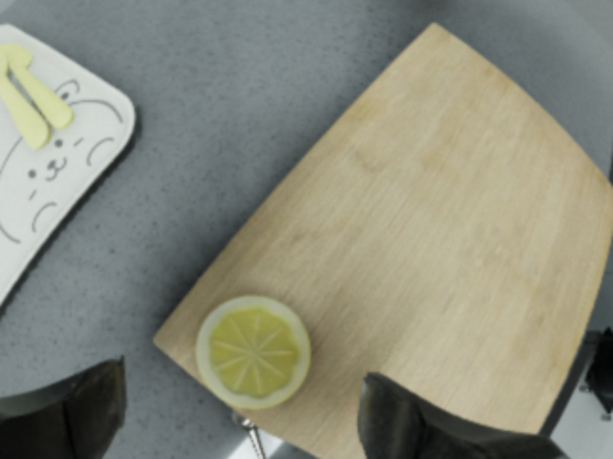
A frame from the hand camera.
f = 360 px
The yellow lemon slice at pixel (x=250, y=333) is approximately 0.057 metres in width.
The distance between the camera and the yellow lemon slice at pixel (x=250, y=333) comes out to 0.174 metres.
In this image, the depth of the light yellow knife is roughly 0.204 metres.
